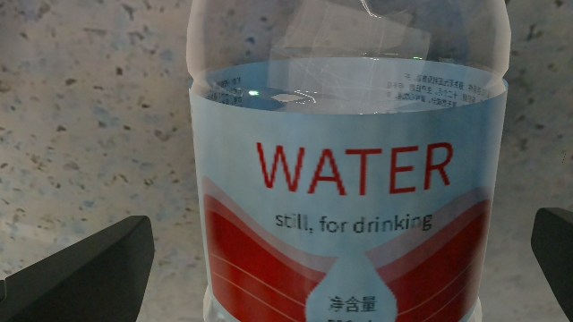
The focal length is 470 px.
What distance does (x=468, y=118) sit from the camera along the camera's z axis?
2.95 inches

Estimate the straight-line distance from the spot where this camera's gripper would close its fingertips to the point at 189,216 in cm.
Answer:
6.2

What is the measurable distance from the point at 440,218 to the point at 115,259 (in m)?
0.059

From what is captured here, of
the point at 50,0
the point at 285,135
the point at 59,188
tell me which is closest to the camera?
the point at 285,135

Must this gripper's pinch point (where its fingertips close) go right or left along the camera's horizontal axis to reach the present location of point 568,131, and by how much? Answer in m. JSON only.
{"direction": "right", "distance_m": 0.072}

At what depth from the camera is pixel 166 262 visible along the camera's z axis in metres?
0.157

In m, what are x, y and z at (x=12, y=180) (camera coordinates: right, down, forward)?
(-0.086, 0.006, 0.146)

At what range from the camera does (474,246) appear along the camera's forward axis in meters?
0.087

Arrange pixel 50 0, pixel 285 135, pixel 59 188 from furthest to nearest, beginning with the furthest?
1. pixel 59 188
2. pixel 50 0
3. pixel 285 135

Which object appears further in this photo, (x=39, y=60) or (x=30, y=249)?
(x=30, y=249)

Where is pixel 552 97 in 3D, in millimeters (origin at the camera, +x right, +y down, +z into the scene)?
(78, -18, 136)

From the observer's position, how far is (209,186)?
0.292 ft

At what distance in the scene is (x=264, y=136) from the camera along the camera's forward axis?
7.5 cm

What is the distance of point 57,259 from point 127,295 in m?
0.017

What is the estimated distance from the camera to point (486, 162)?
8.2cm

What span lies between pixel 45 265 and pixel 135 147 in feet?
0.223

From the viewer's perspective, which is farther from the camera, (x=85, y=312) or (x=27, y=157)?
(x=27, y=157)

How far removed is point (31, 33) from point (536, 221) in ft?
0.453

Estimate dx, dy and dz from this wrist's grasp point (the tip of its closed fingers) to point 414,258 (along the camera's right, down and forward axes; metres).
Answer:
(0.009, 0.000, -0.027)

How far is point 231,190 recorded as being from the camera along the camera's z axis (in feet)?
0.273

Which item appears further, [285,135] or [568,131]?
[568,131]

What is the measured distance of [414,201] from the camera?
7.6 cm

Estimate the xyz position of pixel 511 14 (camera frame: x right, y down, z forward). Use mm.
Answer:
(62, -40, 127)

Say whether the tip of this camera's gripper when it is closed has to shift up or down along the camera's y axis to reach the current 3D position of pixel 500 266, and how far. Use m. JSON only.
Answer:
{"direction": "down", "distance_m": 0.019}

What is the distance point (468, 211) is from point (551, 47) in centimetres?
7.6

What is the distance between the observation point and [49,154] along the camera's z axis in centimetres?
14.3

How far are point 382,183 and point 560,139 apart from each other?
0.096m
